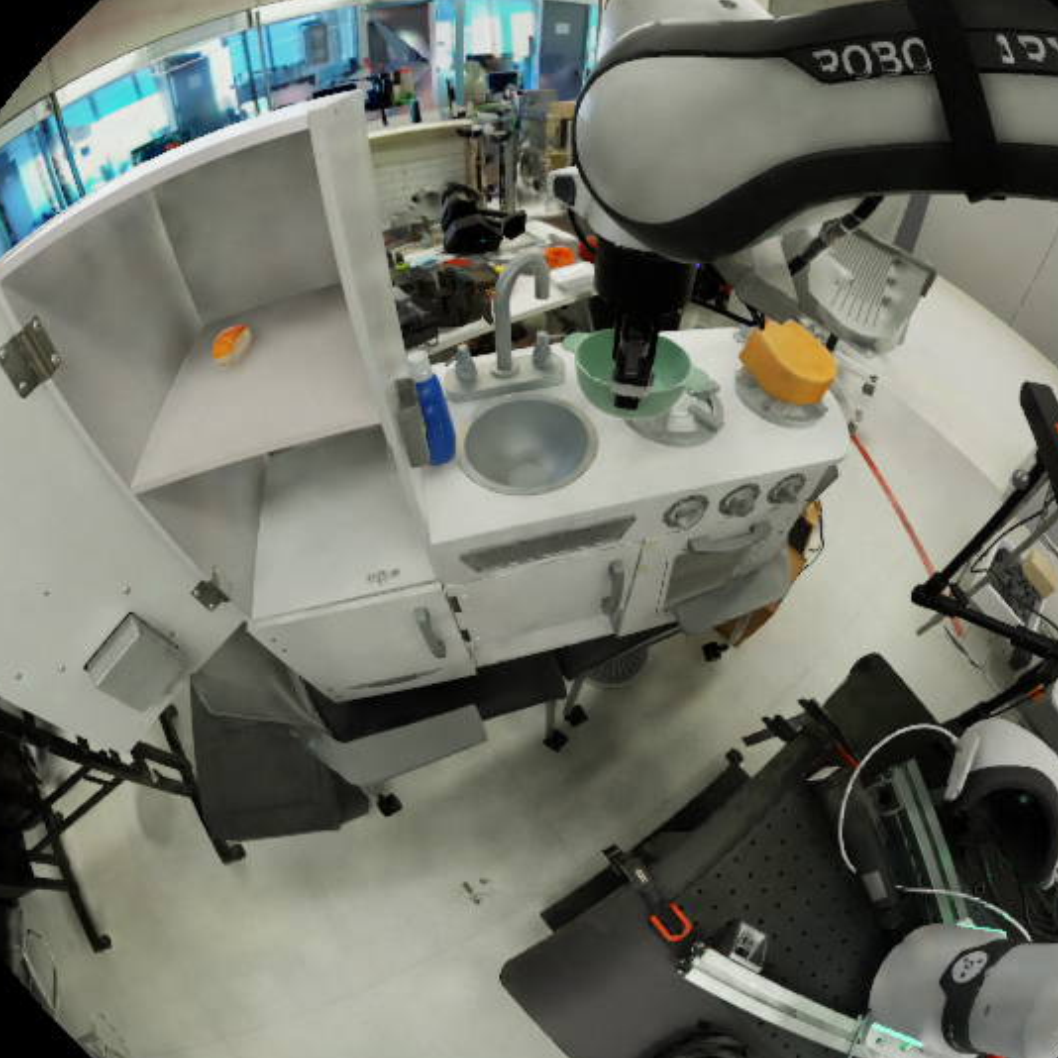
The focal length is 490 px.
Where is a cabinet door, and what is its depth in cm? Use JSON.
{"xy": [496, 613], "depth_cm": 62.5}
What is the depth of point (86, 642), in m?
0.30
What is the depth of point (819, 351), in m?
0.58
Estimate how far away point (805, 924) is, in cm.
36.2
